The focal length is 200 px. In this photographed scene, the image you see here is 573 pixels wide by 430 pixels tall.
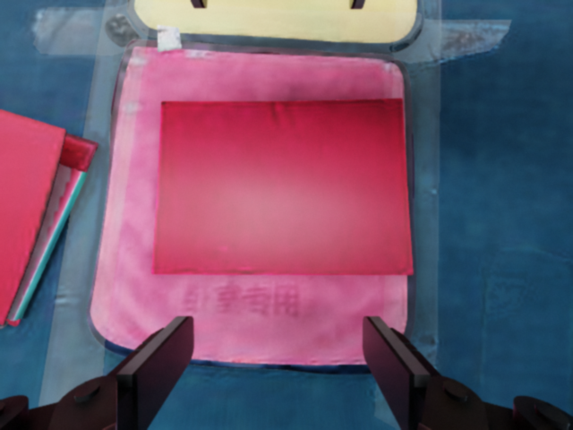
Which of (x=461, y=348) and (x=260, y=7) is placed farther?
(x=260, y=7)

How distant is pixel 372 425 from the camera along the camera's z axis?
0.17 meters

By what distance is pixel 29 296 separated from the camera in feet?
0.57

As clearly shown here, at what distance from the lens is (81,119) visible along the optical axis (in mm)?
195

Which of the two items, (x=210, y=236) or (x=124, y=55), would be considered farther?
(x=124, y=55)

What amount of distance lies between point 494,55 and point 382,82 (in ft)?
0.40

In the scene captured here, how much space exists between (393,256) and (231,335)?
6.00 inches

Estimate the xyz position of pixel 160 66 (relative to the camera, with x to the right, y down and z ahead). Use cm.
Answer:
(-12.5, -14.7, 19.5)

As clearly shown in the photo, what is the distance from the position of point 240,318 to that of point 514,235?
0.856 ft

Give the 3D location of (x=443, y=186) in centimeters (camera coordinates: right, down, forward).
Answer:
(14.9, -2.7, 18.7)

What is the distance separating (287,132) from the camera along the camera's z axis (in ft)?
0.58

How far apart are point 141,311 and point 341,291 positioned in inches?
6.96

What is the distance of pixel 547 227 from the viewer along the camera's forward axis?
0.600 ft

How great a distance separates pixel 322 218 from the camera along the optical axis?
0.17 metres

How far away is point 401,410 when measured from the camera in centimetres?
6.6

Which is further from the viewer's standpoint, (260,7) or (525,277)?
(260,7)

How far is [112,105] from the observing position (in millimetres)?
191

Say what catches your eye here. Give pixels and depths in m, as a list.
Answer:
- red notebook (221,160): 0.175 m
